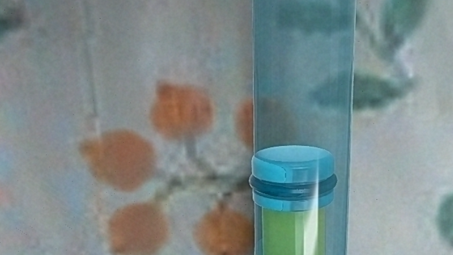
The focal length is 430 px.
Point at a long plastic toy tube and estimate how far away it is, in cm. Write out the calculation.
Pixel: (291, 232)
Opposite edges: (254, 146), (351, 146)
Size in the image = 351 - 254 = 97 px
Actual size ~ 2.5 cm
Distance from the camera = focal length * actual size / size in the image = 430 * 2.5 / 97 = 11.1 cm
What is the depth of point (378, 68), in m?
0.14
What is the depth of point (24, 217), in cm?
15.4
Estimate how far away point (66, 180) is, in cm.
15.2
